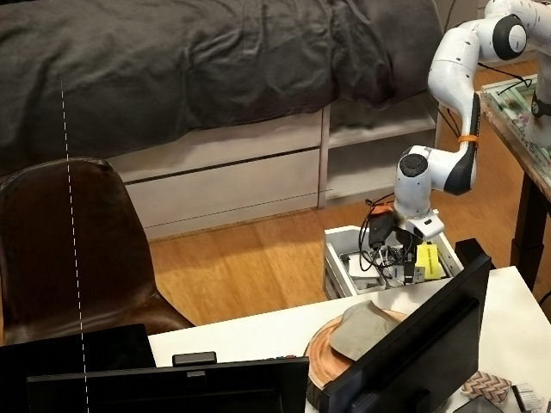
What distance separates the black monitor at 394,368 from the surface at 122,107 (metres)? Format: JSON Answer: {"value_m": 1.8}
Who's closer to the camera, the black monitor at 394,368 or the surface at 122,107? Format: JSON Answer: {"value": "black monitor at 394,368"}
Need to know if the surface at 237,89 is further from the camera than the surface at 477,103. Format: JSON Answer: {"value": true}
how far the surface at 477,103 from the surface at 348,64
Measure in metres. Format: JSON Answer: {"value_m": 1.2}
Please estimate how far the surface at 114,98 lies from the surface at 237,89. Measure in metres. Format: JSON Answer: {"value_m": 0.4}
How much larger is the depth of the surface at 348,64 than that of the surface at 502,31 (metres)? Format: JSON Answer: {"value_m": 1.1}
I'd like the distance from the camera to the surface at 114,98. Measure in metres. Format: JSON Answer: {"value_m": 4.8}
